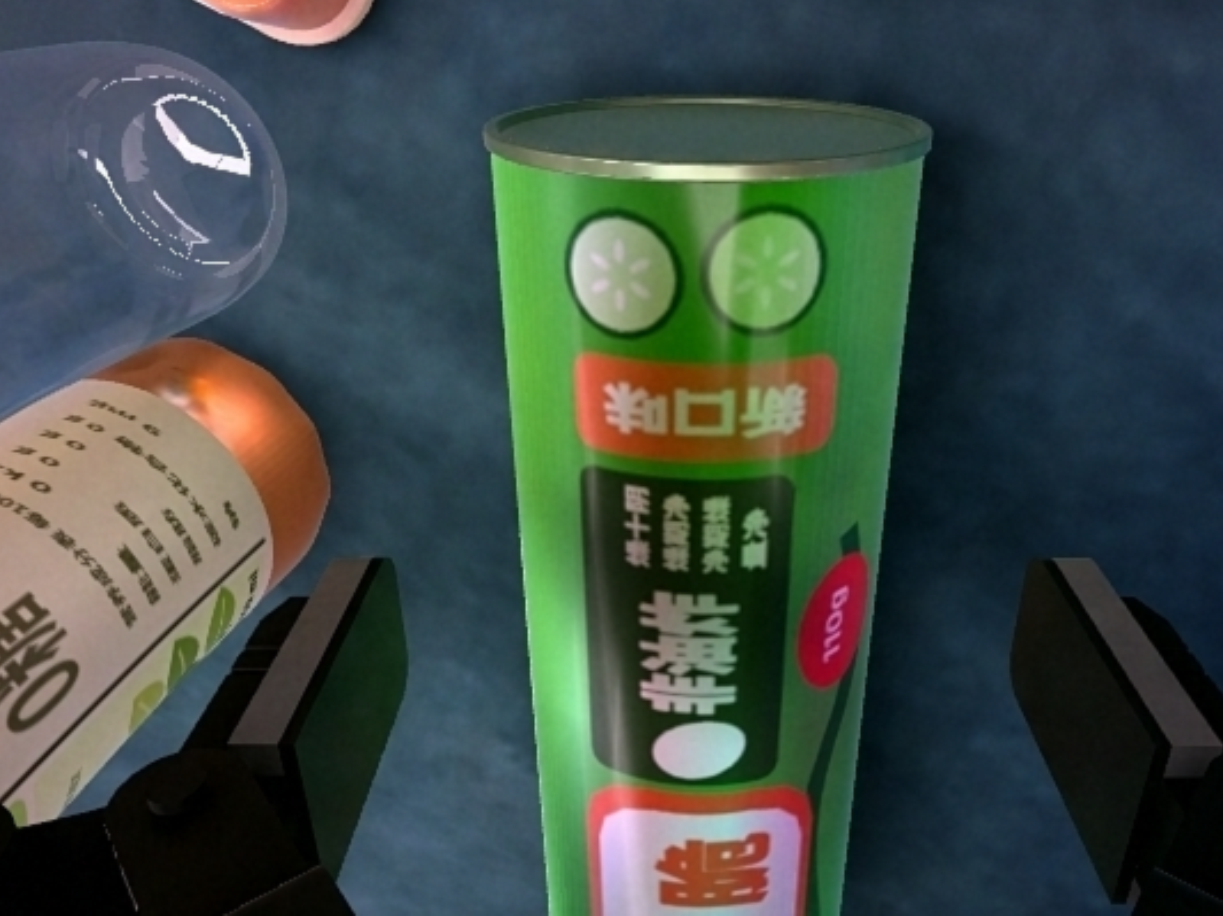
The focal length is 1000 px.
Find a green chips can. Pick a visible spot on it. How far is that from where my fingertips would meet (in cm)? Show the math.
Where the fingertips would meet: pixel (708, 591), depth ≈ 14.0 cm
Green chips can: pixel (643, 501), depth ≈ 14.8 cm
Ahead = object depth - fingertip depth = 14.8 - 14.0 = 0.8 cm
Right of the fingertips ≈ -0.9 cm
Down from the fingertips ≈ -1.2 cm
Distance = sqrt(ahead^2 + right^2 + down^2) = sqrt(0.8^2 + (-0.9)^2 + (-1.2)^2) = 1.7 cm
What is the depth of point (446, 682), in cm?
26.3
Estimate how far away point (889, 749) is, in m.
0.25
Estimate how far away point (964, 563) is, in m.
0.22
